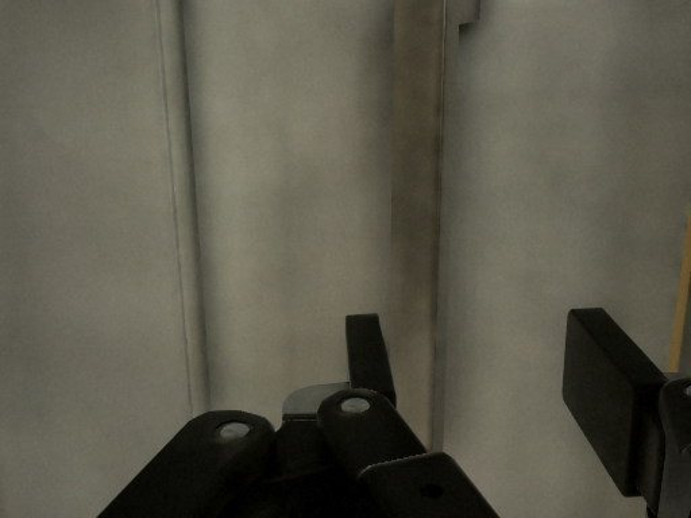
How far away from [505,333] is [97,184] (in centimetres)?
12.6

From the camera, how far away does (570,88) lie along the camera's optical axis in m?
0.197

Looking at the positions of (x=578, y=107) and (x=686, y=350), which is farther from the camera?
(x=686, y=350)

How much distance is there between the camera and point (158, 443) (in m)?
0.265

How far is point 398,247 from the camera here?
0.193 m

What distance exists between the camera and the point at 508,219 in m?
0.213

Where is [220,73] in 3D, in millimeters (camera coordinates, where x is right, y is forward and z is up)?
(-35, 231, 52)

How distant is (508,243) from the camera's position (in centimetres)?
21.5

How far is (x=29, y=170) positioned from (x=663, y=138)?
0.181m

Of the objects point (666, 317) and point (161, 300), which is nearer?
point (666, 317)

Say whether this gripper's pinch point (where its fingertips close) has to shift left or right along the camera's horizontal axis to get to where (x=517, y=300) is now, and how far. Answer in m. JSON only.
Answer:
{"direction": "right", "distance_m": 0.019}

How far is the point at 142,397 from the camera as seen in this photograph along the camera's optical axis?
0.261 metres

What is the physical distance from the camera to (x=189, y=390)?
10.04 inches

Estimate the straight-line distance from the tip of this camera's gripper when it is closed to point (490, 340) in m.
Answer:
0.053

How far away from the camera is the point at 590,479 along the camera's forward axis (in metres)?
0.226

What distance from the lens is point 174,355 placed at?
9.90 inches

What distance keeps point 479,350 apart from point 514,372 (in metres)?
0.011

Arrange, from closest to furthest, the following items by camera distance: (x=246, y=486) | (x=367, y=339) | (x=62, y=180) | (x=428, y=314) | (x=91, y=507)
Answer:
1. (x=246, y=486)
2. (x=367, y=339)
3. (x=428, y=314)
4. (x=62, y=180)
5. (x=91, y=507)

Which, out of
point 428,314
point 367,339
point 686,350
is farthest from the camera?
point 686,350

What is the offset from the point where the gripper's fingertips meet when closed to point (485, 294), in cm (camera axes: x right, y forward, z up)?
(1.1, 4.7, 1.0)

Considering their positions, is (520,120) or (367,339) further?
(520,120)

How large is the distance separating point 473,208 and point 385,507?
0.130 metres

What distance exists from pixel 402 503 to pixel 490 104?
13.3 cm

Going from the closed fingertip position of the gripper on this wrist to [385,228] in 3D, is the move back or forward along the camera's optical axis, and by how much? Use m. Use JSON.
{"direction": "forward", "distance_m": 0.053}

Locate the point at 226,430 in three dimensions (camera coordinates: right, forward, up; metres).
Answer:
(-0.017, 0.119, -0.025)

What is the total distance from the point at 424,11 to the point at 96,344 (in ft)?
0.501

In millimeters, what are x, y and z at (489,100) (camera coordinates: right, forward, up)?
(36, 205, 40)
